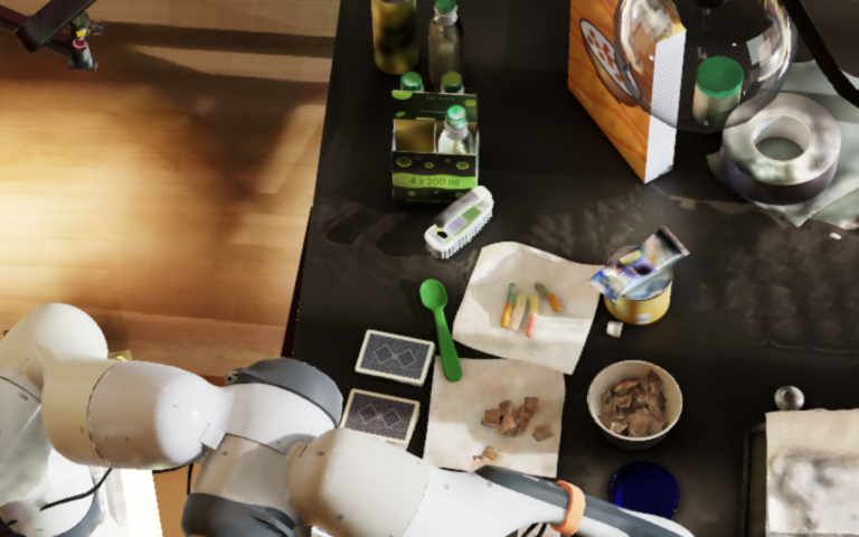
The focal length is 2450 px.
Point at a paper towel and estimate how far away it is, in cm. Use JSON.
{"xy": [565, 348], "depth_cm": 308.6}
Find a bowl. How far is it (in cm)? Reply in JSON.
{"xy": [630, 366], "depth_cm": 300.4}
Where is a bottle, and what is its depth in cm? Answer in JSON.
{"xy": [440, 41], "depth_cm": 324.9}
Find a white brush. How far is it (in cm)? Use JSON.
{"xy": [460, 228], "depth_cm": 316.3}
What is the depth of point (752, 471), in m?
2.953
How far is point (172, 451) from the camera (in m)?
2.405
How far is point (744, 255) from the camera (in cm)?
316.5
